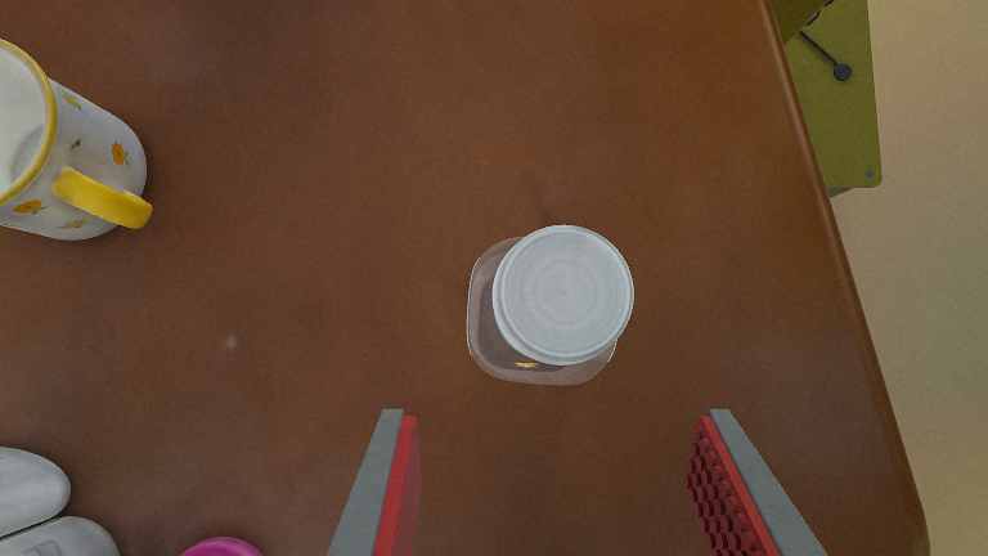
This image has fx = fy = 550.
I'm trying to aim at the surface at x=25, y=523 — tell me the sideways and up/down shift. No need to be exact. 0.29 meters to the left and 0.18 meters down.
Is the surface at x=17, y=147 to the gripper's left or to its right? The surface at x=17, y=147? left.
Do you know how far the fingertips are from the surface at x=39, y=196? No need to be exact. roughly 0.32 meters
How far ahead, along the approach direction, is the surface at x=25, y=523 from the gripper fingers? No need to be exact. Roughly 0.12 meters ahead of the tips.
